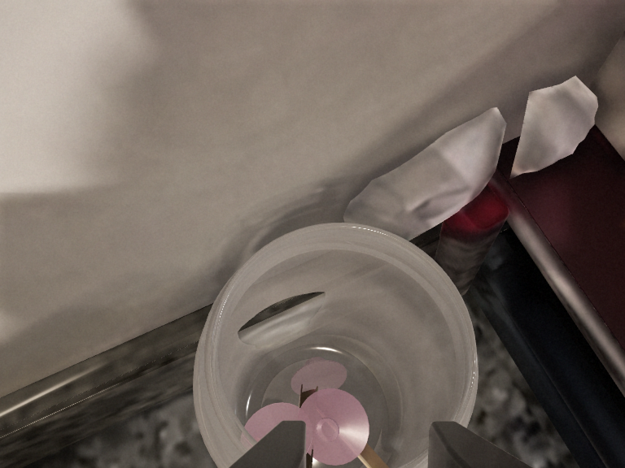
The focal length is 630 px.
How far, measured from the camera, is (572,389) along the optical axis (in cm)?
25.1

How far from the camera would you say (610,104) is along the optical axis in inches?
7.90

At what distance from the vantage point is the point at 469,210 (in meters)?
0.212

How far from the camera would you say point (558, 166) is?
209 millimetres

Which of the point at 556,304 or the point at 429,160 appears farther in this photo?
the point at 556,304

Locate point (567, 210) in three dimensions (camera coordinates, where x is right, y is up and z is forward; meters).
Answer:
(0.082, 0.008, 0.203)

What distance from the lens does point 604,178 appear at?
0.207 meters

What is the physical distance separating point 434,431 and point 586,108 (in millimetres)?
132

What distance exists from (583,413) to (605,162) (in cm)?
10.3

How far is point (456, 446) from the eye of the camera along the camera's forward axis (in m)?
0.091

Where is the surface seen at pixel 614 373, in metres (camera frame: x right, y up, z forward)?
(0.093, -0.043, 0.194)

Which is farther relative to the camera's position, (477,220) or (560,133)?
(477,220)

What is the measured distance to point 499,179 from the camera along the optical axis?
0.212 meters

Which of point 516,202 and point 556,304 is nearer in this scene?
point 516,202

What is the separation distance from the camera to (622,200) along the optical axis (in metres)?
0.204

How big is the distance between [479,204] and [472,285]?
8.3 centimetres

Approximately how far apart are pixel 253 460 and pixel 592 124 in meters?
0.159

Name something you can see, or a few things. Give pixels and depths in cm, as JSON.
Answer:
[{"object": "pink disc", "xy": [340, 412], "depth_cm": 24.9}, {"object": "crumpled white tissue", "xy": [471, 158], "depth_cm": 19.9}]
